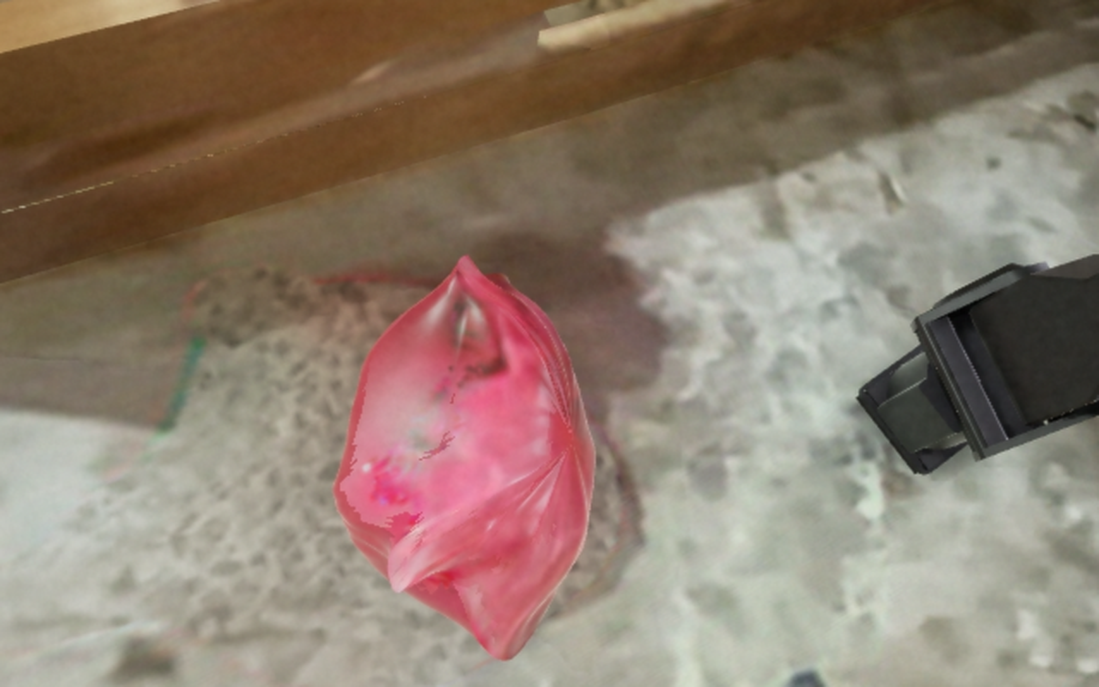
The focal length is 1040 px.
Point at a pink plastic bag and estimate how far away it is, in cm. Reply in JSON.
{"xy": [433, 478], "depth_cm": 48.8}
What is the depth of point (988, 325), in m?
0.541
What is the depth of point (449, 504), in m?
0.478
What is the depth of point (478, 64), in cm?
57.8
